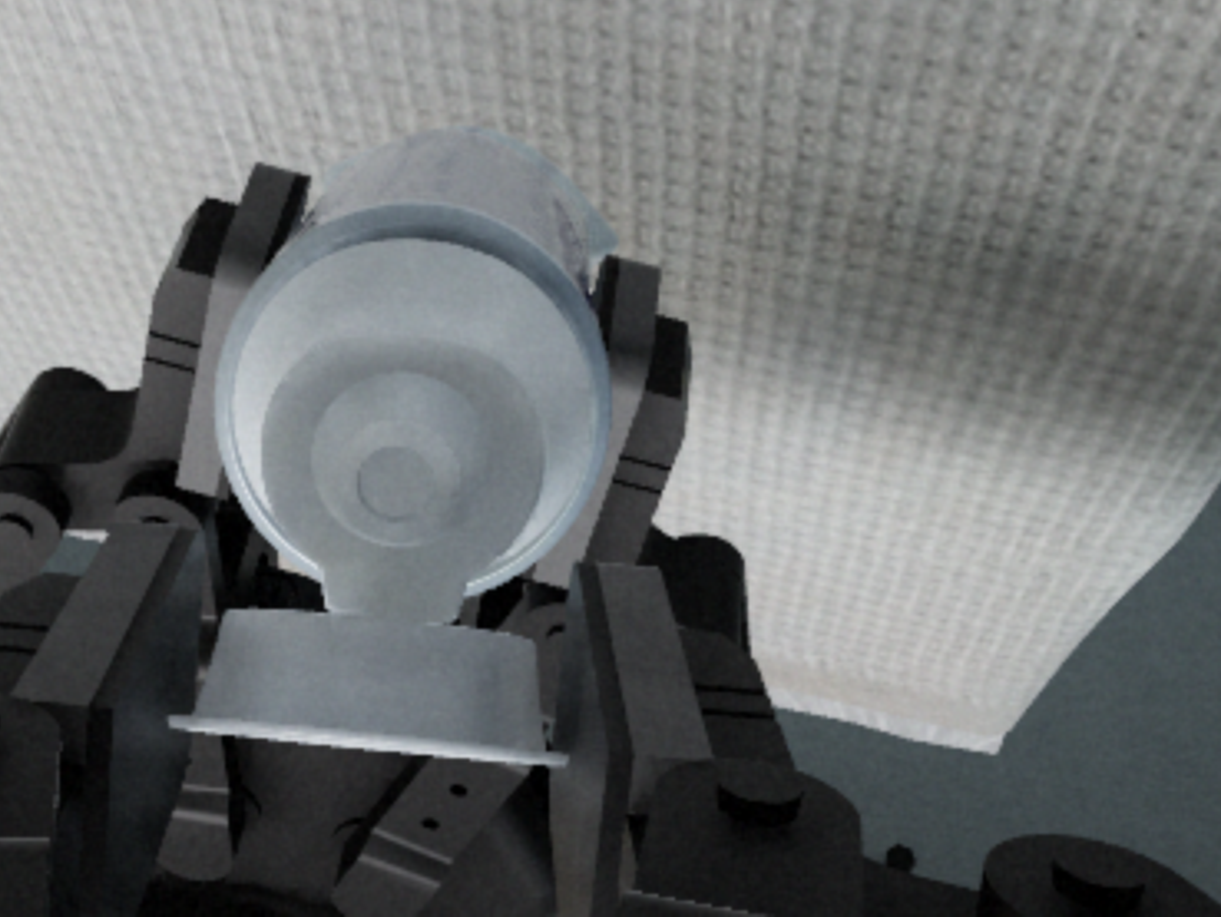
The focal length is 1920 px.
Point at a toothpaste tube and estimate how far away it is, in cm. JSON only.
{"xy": [481, 428], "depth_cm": 16.0}
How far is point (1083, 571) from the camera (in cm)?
61.7
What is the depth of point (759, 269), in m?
0.508
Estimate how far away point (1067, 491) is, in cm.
57.0
